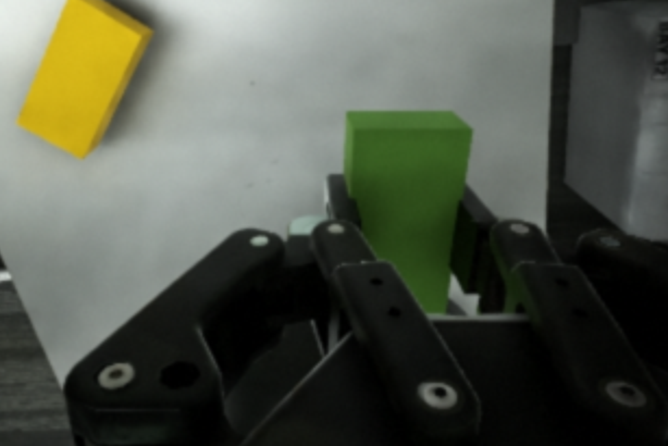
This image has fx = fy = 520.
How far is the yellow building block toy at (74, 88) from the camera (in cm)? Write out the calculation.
True size ≈ 6.6 cm
Edges: (49, 141), (114, 6)
Apparent size = √((114 − 49)² + (141 − 6)²) = 150 px
Distance from the camera = focal length × true size ÷ apparent size = 520 × 6.6 ÷ 150 = 22.9 cm
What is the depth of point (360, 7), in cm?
23.1
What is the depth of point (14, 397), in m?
1.458
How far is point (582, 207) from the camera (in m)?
1.196
